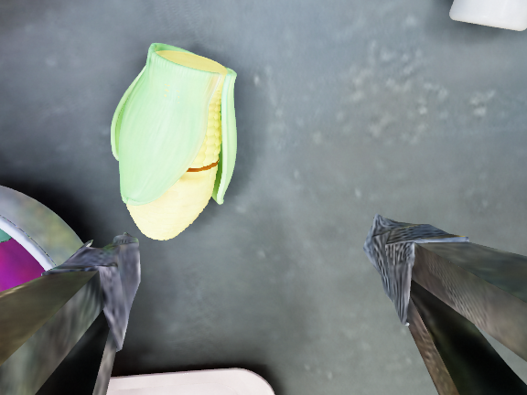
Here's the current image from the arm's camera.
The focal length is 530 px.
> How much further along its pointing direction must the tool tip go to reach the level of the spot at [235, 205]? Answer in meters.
~0.082 meters
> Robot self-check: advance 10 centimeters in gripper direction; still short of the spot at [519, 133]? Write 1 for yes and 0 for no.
0
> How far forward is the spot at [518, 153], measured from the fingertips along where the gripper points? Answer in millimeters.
~66 millimeters
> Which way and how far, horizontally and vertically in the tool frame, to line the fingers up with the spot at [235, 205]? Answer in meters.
left: 0.003 meters and down: 0.041 meters
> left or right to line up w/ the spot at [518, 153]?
right
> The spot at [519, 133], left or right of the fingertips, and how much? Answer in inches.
right: 4.4 inches
